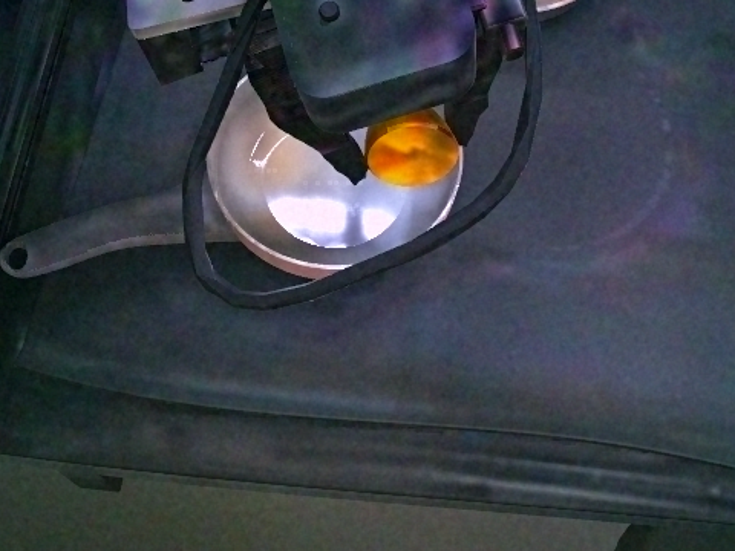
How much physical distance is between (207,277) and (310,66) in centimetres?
6.2

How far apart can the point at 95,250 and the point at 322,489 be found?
0.137 meters

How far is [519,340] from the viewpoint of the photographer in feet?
1.411

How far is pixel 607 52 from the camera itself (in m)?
0.492

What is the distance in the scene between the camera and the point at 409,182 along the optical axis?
402 mm

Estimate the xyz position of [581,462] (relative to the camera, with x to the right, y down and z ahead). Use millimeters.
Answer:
(92, 81, 411)

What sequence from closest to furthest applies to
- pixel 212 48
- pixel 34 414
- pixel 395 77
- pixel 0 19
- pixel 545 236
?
1. pixel 395 77
2. pixel 212 48
3. pixel 34 414
4. pixel 545 236
5. pixel 0 19

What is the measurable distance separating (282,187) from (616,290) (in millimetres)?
163

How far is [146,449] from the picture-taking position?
0.408 m

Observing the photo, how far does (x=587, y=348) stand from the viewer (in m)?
0.430

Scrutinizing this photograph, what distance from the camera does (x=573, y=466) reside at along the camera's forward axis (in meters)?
0.410

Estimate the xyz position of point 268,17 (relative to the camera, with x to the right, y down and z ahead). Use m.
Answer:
(-0.033, -0.086, 0.320)

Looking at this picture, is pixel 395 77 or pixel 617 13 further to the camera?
pixel 617 13

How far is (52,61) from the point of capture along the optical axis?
474mm

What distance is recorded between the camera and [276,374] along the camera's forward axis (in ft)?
1.381

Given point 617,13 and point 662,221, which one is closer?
point 662,221

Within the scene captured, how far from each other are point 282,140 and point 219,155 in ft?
0.115

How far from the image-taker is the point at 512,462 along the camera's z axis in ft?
1.345

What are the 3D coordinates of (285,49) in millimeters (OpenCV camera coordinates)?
(-20, -56, 237)

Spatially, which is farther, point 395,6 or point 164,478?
point 164,478

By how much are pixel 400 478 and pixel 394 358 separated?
2.07 inches

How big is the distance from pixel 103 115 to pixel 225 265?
100 millimetres

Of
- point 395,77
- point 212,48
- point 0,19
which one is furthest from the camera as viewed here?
point 0,19
